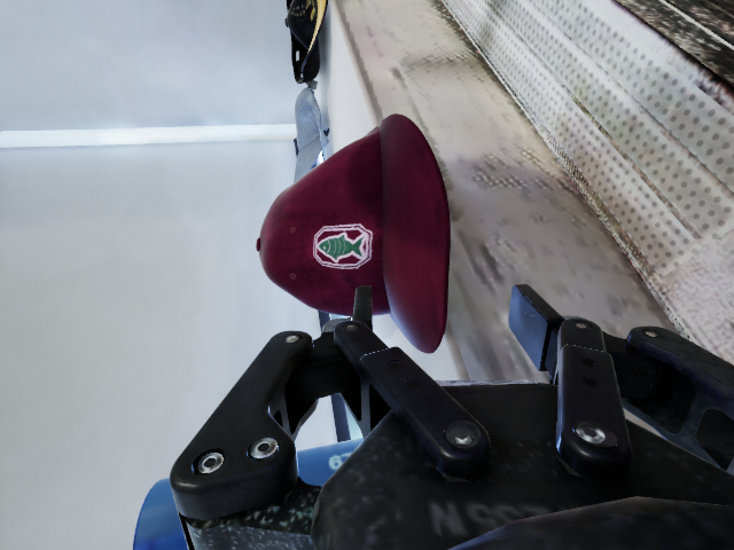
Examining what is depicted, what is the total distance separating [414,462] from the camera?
0.069 m

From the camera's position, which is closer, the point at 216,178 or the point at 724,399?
the point at 724,399

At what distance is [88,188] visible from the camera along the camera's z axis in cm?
83.9

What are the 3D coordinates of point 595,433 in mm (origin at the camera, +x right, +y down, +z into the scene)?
(44, 30, 67)

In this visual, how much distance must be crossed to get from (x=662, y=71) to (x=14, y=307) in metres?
0.947

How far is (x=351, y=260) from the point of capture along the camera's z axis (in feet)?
0.904

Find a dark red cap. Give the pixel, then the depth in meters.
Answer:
(337, 230), 0.281 meters

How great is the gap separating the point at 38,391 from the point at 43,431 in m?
0.069

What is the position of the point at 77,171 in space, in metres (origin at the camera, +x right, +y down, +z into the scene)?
(-0.721, -0.258, 0.869)

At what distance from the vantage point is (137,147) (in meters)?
0.945

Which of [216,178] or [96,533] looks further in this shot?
[216,178]

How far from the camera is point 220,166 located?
0.929 m

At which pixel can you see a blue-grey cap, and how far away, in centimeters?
(310, 109), 68.8 centimeters

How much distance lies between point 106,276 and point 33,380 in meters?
0.210

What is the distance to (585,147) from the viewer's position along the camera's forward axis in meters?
0.308

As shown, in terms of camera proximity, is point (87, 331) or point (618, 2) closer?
point (618, 2)

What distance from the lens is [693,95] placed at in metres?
0.221

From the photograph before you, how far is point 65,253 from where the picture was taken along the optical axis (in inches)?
28.09
